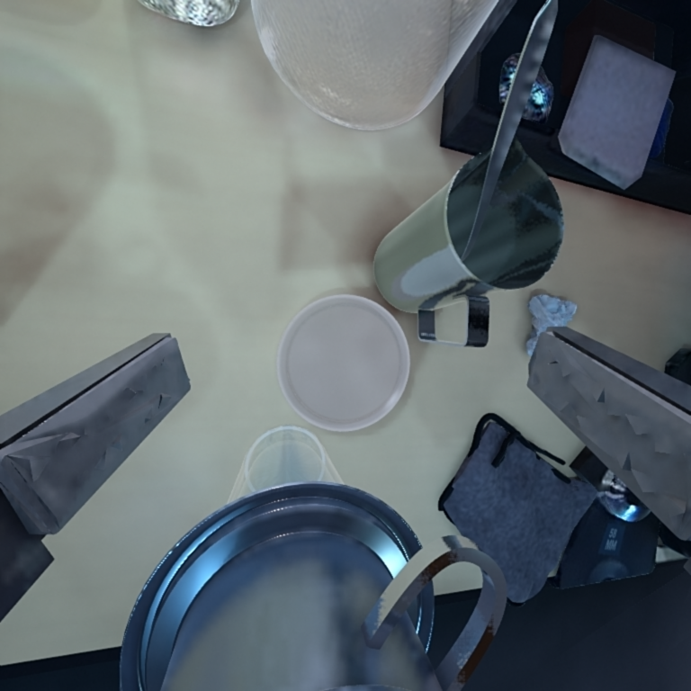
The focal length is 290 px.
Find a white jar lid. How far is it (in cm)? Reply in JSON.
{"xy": [335, 344], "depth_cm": 20.3}
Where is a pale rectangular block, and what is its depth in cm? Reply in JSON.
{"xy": [634, 108], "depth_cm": 21.1}
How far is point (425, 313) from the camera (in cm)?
20.8
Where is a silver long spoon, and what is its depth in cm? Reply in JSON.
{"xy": [492, 174], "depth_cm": 13.0}
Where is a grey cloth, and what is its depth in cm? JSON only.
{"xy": [512, 504], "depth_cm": 24.7}
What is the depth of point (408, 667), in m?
0.06
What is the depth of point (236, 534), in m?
0.08
